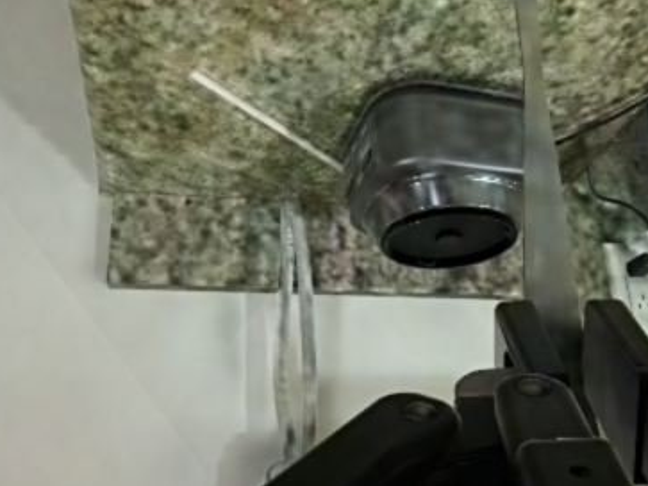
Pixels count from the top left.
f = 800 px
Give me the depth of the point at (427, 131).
Approximately 0.654 m.
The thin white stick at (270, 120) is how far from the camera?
Approximately 0.725 m.
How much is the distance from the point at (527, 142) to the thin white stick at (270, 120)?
Approximately 0.557 m.
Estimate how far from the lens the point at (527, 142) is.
Approximately 0.183 m.
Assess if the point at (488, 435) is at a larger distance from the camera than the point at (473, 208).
Nope.
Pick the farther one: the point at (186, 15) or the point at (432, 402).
The point at (186, 15).
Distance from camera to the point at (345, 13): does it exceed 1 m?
Nope.
